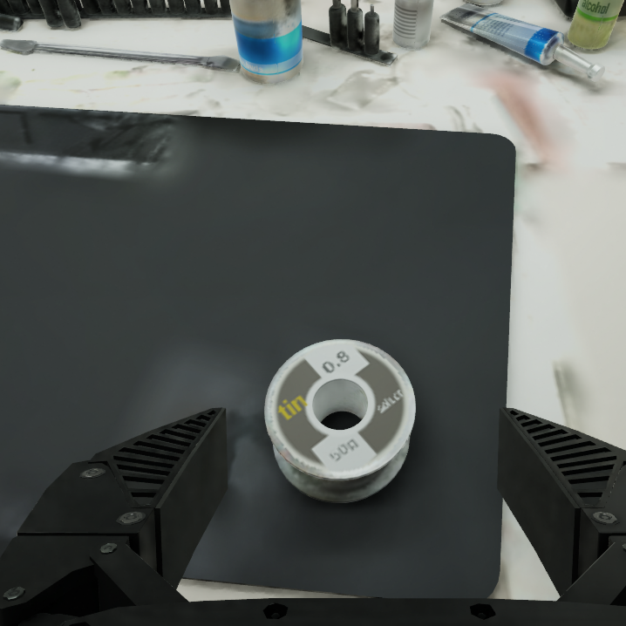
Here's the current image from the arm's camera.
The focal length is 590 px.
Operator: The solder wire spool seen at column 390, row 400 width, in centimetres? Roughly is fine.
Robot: Best guess: 6 centimetres.
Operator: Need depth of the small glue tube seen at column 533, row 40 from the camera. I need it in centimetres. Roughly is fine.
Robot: It's about 40 centimetres away.
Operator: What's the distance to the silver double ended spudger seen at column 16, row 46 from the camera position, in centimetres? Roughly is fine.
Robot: Maybe 43 centimetres.
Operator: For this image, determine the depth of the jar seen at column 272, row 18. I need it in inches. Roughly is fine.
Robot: The jar seen at column 272, row 18 sits about 14 inches away.
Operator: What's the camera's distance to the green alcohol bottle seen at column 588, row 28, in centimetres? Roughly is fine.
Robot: Roughly 41 centimetres from the viewpoint.
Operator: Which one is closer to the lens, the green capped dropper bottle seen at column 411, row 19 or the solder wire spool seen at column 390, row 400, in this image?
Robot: The solder wire spool is the nearer one.
